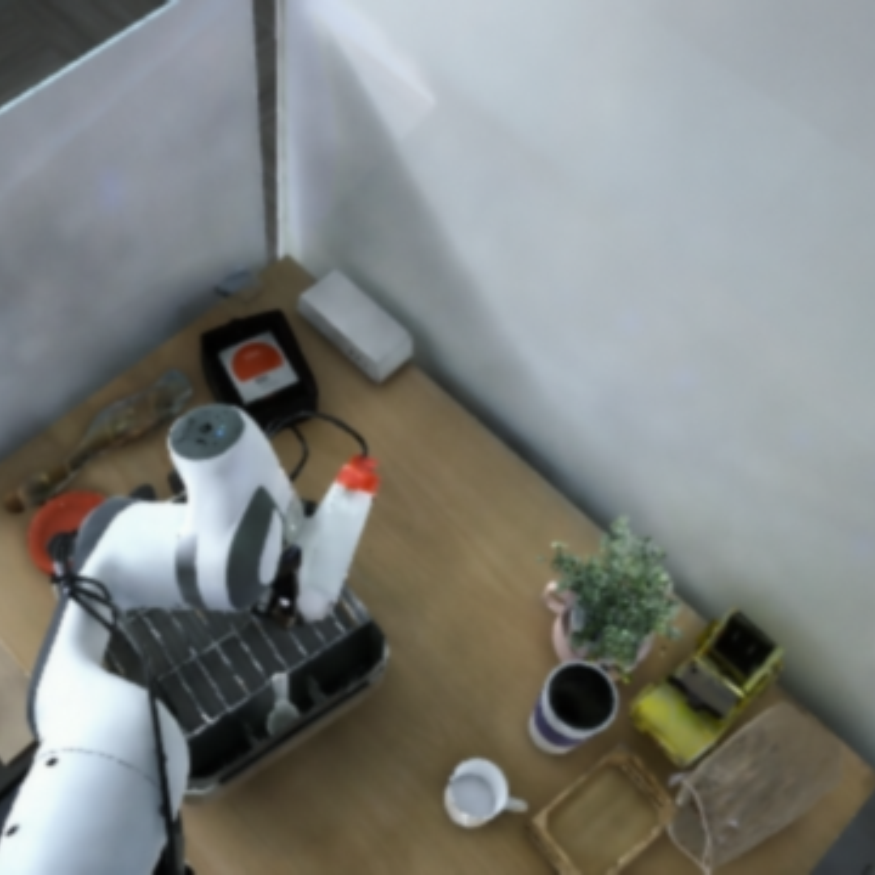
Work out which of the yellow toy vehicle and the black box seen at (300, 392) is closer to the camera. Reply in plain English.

That's the yellow toy vehicle.

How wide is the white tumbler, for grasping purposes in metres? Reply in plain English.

Approximately 0.08 metres.

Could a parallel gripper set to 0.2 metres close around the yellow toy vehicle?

Yes.

